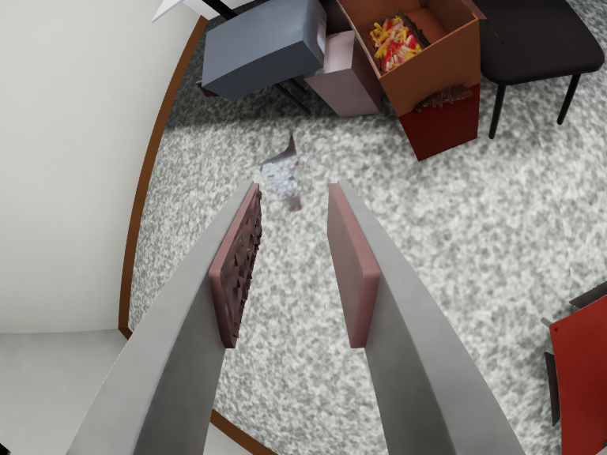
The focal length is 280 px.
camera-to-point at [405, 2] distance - 666 millimeters
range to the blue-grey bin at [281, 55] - 738 millimeters
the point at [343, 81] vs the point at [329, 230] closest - the point at [329, 230]
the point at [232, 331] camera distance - 52 millimeters
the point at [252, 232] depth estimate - 78 millimeters
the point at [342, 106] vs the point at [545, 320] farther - the point at [342, 106]
